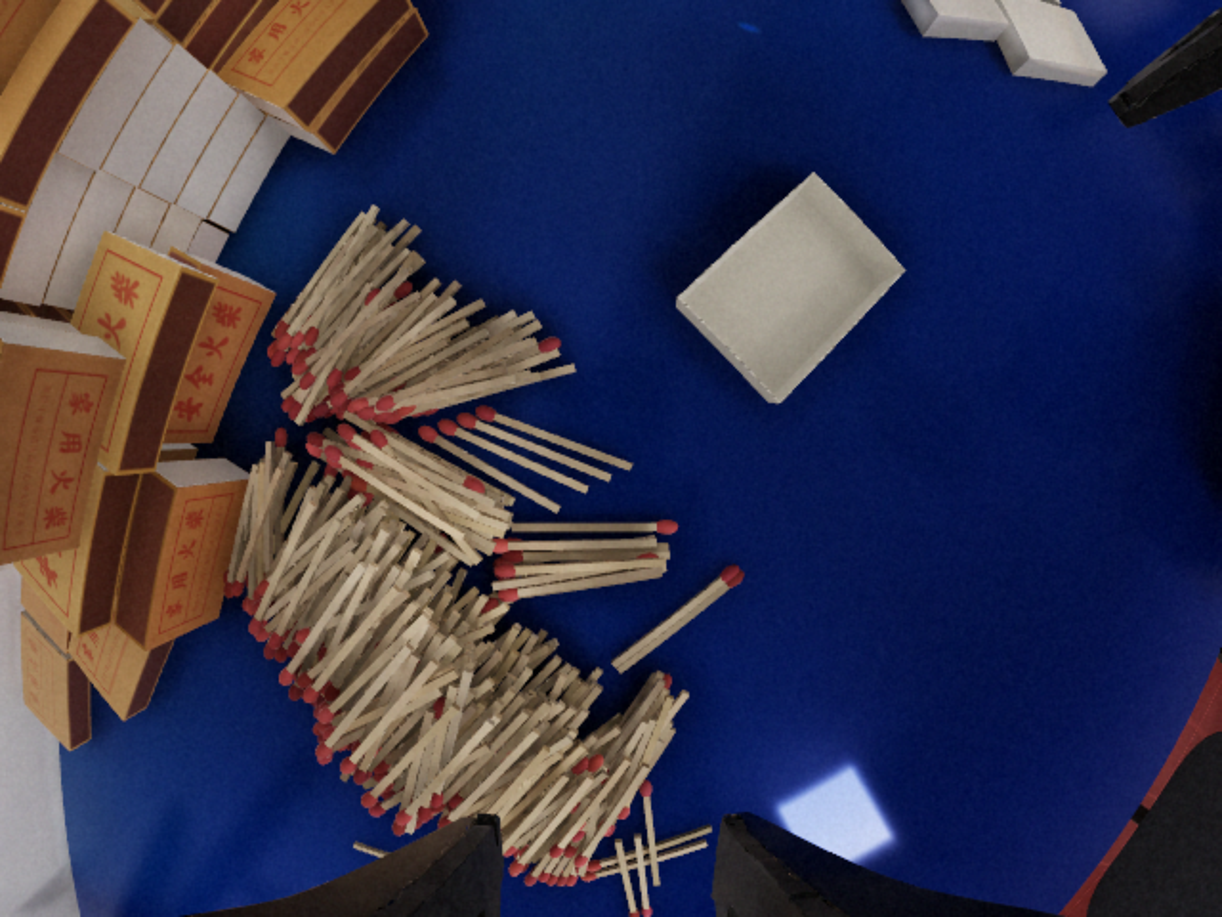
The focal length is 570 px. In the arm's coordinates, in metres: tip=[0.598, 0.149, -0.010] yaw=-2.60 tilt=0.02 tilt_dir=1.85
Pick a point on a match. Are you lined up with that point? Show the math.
Match: at (350, 581)
Spot straight below the gripper: (610, 646)
Error right in the image ≈ -0.058 m
Error up in the image ≈ 0.024 m
Image right, in the arm's axes = (cos(yaw), sin(yaw)) = (cos(-2.60), sin(-2.60)) = (-0.857, -0.516)
Image up, in the arm's axes = (-sin(yaw), cos(yaw)) = (0.516, -0.857)
Move = error right · image right + error up · image up = -0.058 · (-0.857, -0.516) + 0.024 · (0.516, -0.857) = (0.062, 0.009) m
Goal = tip + move = (0.598, 0.149) + (0.062, 0.009) = (0.660, 0.158) m
Length of the move = √(0.062² + 0.009²) = 0.063 m
Lined up (within 0.02 m)? 0.063 ≥ 0.02, so no
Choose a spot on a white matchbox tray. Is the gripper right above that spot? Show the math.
White matchbox tray: at (814, 272)
Spot straight below the gripper: (610, 646)
Error right in the image ≈ 0.055 m
Error up in the image ≈ 0.100 m
Image right, in the arm's axes = (cos(yaw), sin(yaw)) = (cos(-2.60), sin(-2.60)) = (-0.857, -0.516)
Image up, in the arm's axes = (-sin(yaw), cos(yaw)) = (0.516, -0.857)
Move = error right · image right + error up · image up = 0.055 · (-0.857, -0.516) + 0.100 · (0.516, -0.857) = (0.004, -0.114) m
Goal = tip + move = (0.598, 0.149) + (0.004, -0.114) = (0.602, 0.035) m
Length of the move = √(0.004² + (-0.114)²) = 0.114 m
Lined up (within 0.02 m)? 0.114 ≥ 0.02, so no
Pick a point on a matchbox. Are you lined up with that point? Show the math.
Matchbox: at (367, 81)
Spot straight below the gripper: (610, 646)
Error right in the image ≈ -0.070 m
Error up in the image ≈ 0.160 m
Image right, in the arm's axes = (cos(yaw), sin(yaw)) = (cos(-2.60), sin(-2.60)) = (-0.857, -0.516)
Image up, in the arm's axes = (-sin(yaw), cos(yaw)) = (0.516, -0.857)
Move = error right · image right + error up · image up = -0.070 · (-0.857, -0.516) + 0.160 · (0.516, -0.857) = (0.143, -0.101) m
Goal = tip + move = (0.598, 0.149) + (0.143, -0.101) = (0.741, 0.048) m
Length of the move = √(0.143² + (-0.101)²) = 0.175 m
Lined up (within 0.02 m)? 0.175 ≥ 0.02, so no
